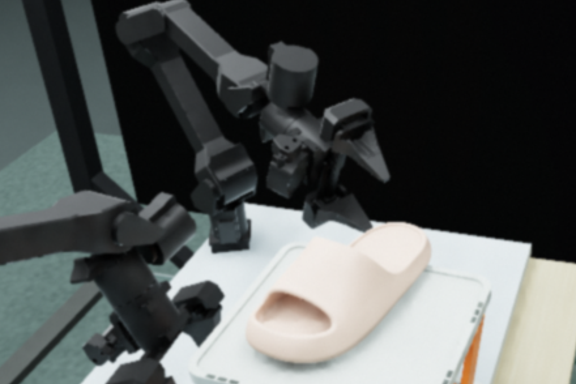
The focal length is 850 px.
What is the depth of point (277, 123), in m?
1.089
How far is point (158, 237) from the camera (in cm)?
93.2
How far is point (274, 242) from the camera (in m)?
1.354
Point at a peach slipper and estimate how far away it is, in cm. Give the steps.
Pixel: (348, 302)
Endpoints: (299, 255), (378, 323)
Apparent size = sqrt((378 - 299)**2 + (323 - 255)**2) = 104 px
Physical size ~ 10.9 cm
Distance = focal length * physical size / apparent size = 850 * 10.9 / 104 = 89.1 cm
